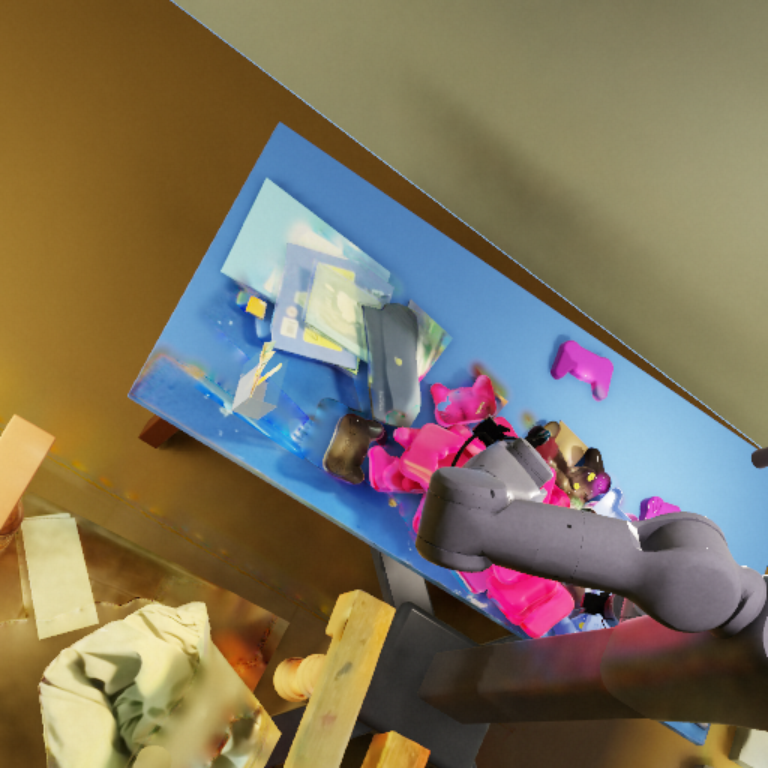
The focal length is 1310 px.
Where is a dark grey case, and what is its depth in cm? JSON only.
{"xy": [386, 336], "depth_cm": 235.2}
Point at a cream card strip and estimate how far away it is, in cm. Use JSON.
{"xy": [68, 573], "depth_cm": 225.6}
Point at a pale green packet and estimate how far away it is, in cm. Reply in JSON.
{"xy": [347, 324], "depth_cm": 234.1}
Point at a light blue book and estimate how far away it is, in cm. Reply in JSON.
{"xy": [278, 216], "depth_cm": 235.2}
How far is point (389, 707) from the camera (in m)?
2.564
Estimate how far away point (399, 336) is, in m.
2.366
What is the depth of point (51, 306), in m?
2.652
